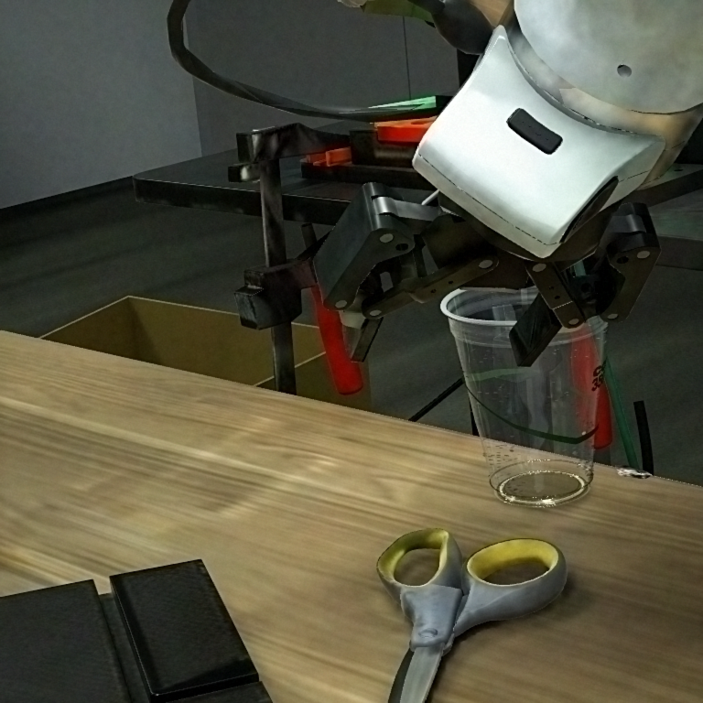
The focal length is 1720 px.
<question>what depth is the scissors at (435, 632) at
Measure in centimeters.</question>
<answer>77.8 centimeters</answer>
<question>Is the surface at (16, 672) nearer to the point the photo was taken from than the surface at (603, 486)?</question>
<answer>yes</answer>
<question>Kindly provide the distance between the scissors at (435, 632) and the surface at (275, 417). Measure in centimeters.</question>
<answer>37.0 centimeters</answer>
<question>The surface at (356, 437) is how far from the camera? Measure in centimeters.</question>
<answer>107.6 centimeters</answer>
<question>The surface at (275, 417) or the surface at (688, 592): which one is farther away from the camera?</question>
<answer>the surface at (275, 417)</answer>
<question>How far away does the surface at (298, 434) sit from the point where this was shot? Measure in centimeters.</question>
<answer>109.2 centimeters</answer>
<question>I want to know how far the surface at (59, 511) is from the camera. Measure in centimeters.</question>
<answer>100.2 centimeters</answer>
